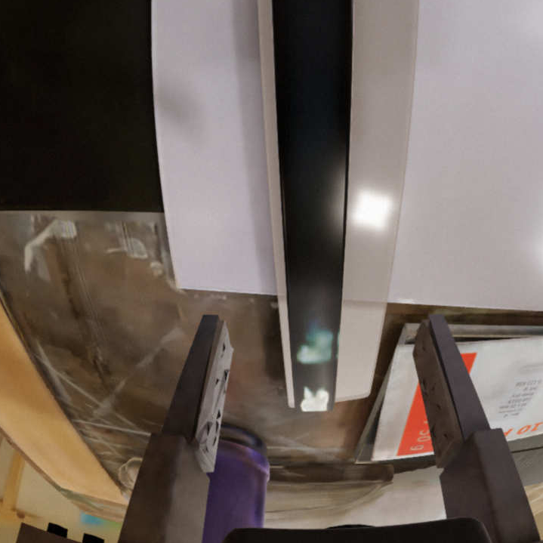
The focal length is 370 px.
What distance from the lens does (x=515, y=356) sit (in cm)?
19.3

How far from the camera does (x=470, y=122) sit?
0.129 meters

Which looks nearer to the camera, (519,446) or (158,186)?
(158,186)

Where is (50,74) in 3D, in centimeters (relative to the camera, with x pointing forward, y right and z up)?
(13.0, -9.9, 8.6)

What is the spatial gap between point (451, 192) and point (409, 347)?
0.297 feet

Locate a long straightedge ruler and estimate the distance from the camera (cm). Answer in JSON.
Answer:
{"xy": [334, 32], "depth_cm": 10.3}

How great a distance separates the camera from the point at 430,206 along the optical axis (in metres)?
0.155

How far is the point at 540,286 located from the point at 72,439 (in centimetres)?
44.1

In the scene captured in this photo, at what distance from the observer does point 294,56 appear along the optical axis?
110 mm

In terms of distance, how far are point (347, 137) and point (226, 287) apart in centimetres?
10.0

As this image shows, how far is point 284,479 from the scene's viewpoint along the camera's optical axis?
1.039ft

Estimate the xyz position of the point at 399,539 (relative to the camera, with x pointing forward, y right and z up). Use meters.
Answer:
(0.023, 0.010, -0.021)

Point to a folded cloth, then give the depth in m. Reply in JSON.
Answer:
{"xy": [313, 479], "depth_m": 0.315}

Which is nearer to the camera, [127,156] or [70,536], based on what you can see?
[127,156]

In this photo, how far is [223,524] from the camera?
22.1 cm

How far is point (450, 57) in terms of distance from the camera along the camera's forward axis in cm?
11.5

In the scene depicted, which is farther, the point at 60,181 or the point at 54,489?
the point at 54,489

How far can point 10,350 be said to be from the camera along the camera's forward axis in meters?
0.247

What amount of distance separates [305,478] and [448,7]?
364mm
